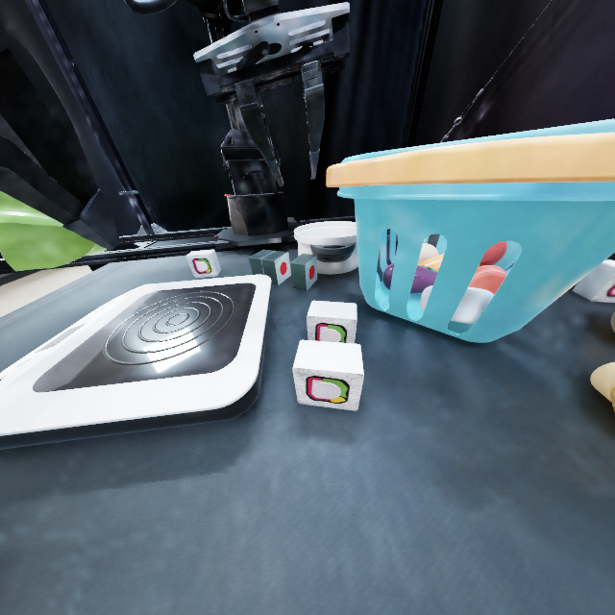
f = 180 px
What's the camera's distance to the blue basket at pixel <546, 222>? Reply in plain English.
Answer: Its depth is about 0.086 m.
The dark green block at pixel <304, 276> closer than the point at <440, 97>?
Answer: yes
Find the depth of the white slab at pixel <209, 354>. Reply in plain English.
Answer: It's 0.115 m away.
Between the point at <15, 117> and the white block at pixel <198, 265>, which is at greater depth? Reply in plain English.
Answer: The white block at pixel <198, 265> is further away.
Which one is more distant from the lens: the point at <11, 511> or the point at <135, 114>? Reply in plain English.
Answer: The point at <135, 114> sits farther back.
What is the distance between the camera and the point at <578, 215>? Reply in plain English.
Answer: 0.080 m, roughly.
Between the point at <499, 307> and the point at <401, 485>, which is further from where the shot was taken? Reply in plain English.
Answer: That's the point at <499, 307>.
